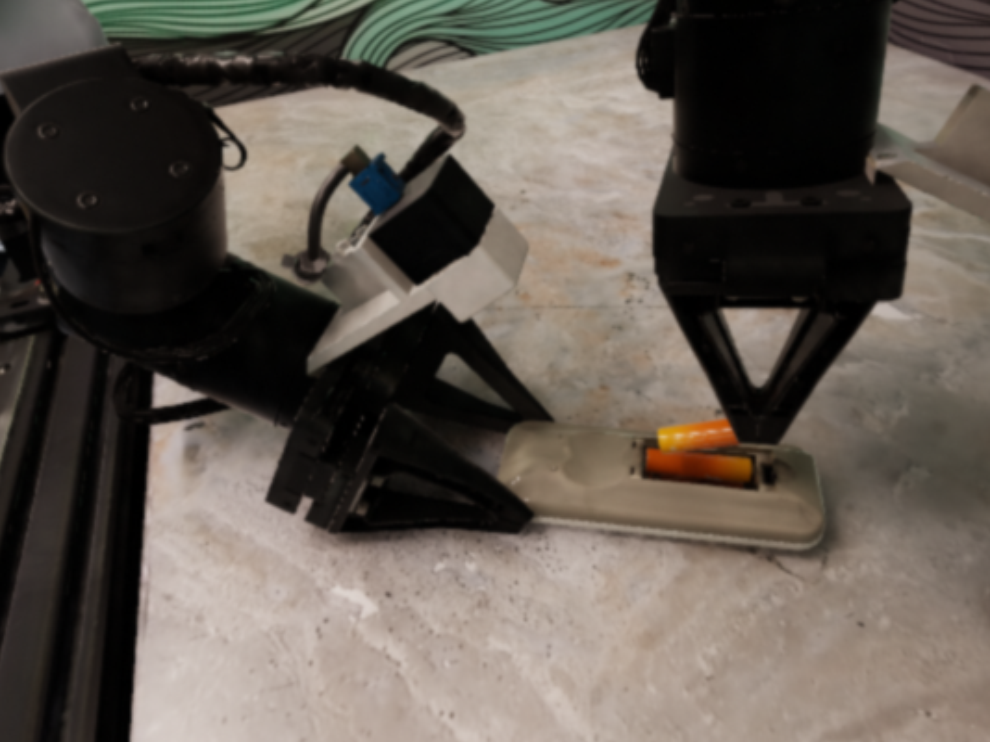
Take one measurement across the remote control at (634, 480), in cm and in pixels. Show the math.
True size ≈ 13.0 cm
Endpoints: (499, 467), (822, 500)
Apparent size = sqrt((822 - 499)^2 + (500 - 467)^2) = 325 px
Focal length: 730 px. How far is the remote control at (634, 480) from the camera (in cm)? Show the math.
Distance from the camera = focal length * true size / apparent size = 730 * 13.0 / 325 = 29.2 cm
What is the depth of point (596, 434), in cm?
32.1
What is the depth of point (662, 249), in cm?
20.3
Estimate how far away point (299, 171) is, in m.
0.608
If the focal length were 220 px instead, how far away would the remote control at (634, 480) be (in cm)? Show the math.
Distance from the camera = focal length * true size / apparent size = 220 * 13.0 / 325 = 8.8 cm
